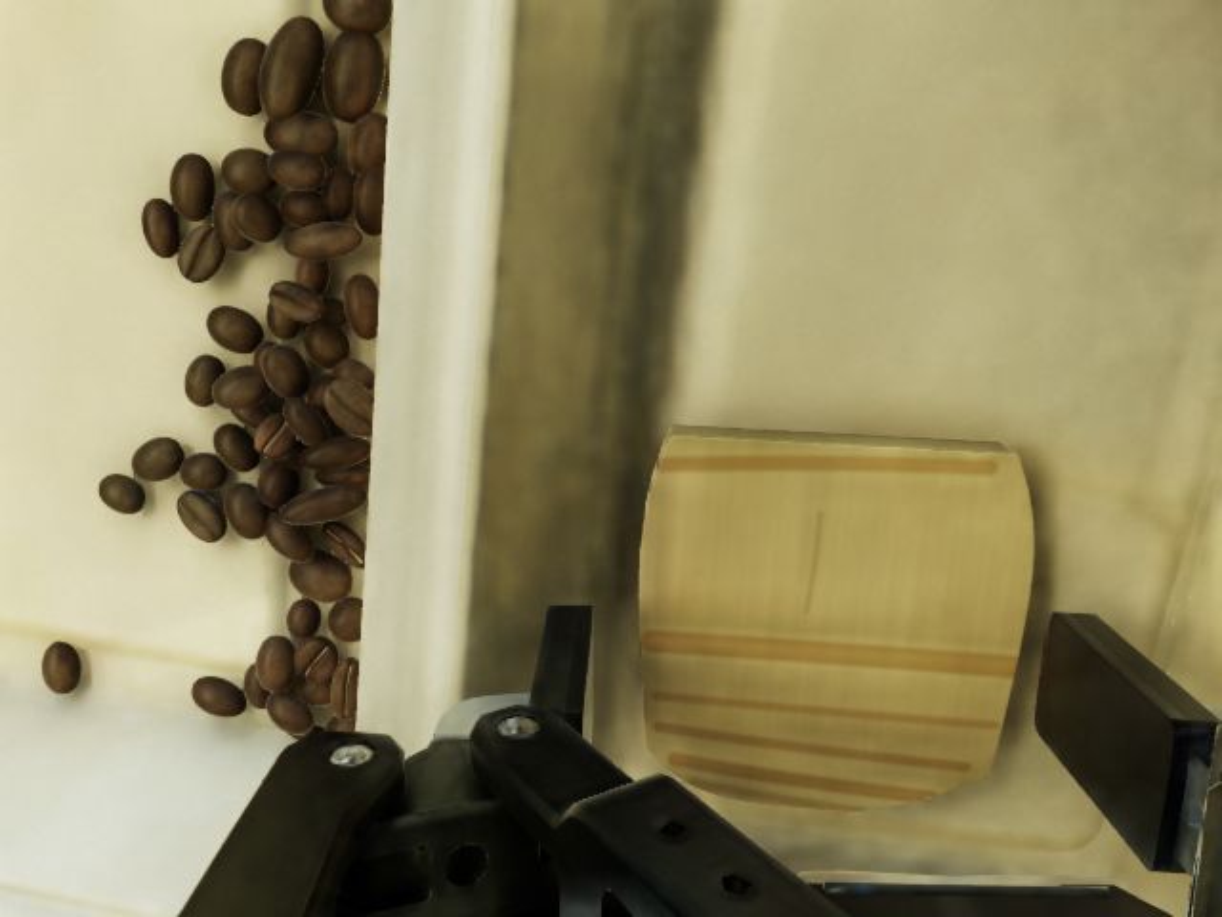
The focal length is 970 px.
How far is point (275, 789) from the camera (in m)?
0.10
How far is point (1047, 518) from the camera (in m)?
0.16
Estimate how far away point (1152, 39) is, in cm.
14.5
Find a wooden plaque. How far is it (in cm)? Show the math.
Position in the image: (896, 692)
Endpoints: (640, 611), (1023, 632)
Size in the image = sqrt((1023 - 640)**2 + (632 - 611)**2) = 384 px
True size ~ 6.3 cm
Depth = focal length * true size / size in the image = 970 * 6.3 / 384 = 15.9 cm
